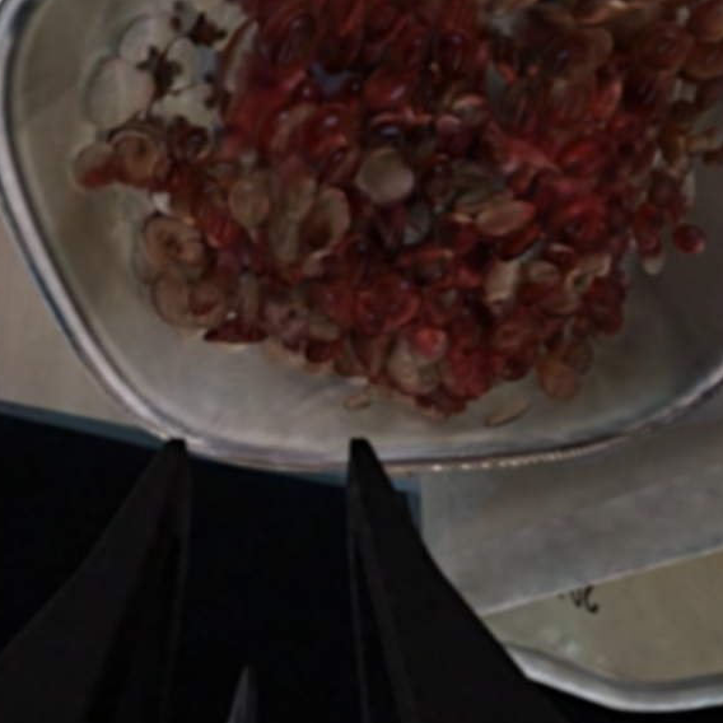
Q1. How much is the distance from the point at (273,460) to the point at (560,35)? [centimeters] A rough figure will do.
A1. 12 cm

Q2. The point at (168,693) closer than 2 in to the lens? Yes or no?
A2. no

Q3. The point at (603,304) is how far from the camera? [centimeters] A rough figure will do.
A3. 17 cm

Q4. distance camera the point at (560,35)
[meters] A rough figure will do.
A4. 0.11 m

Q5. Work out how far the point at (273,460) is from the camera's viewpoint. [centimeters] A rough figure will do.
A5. 18 cm

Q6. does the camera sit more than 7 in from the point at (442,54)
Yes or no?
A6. no

